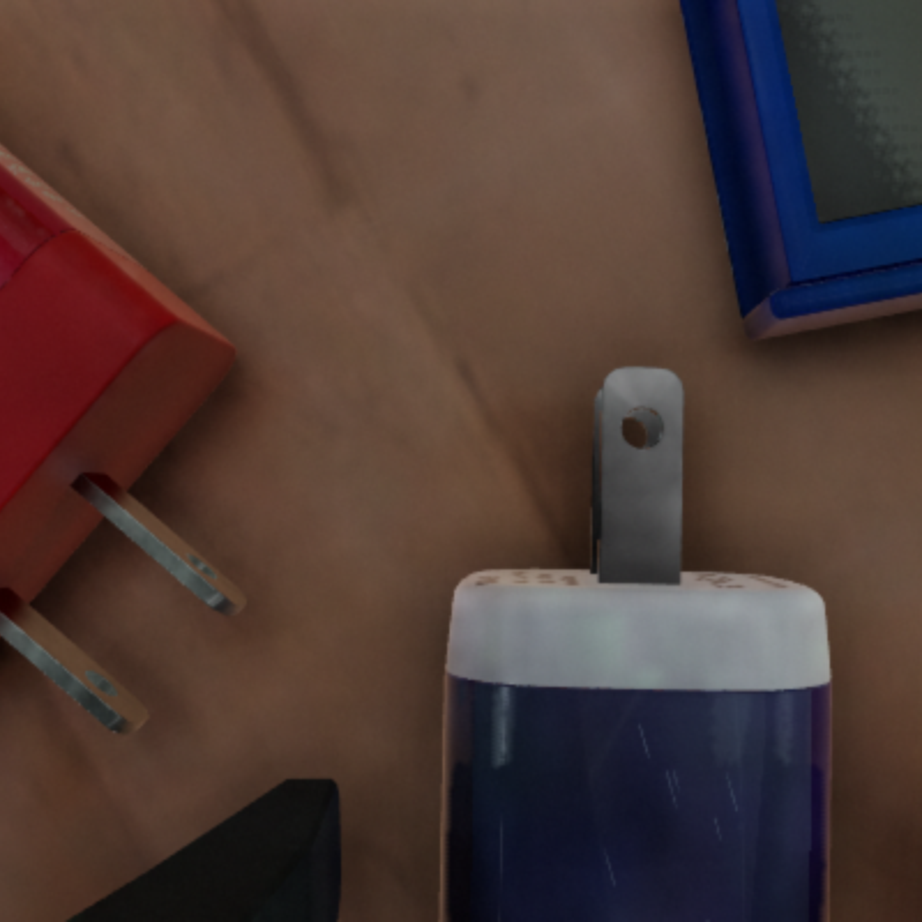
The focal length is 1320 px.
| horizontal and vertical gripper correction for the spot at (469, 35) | Left: 15 mm, up: 66 mm. |
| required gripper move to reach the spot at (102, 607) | Left: 50 mm, up: 14 mm, forward: 21 mm. |
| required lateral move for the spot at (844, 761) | Right. |
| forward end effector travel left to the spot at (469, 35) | 35 mm. |
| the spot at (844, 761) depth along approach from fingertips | 17 mm. |
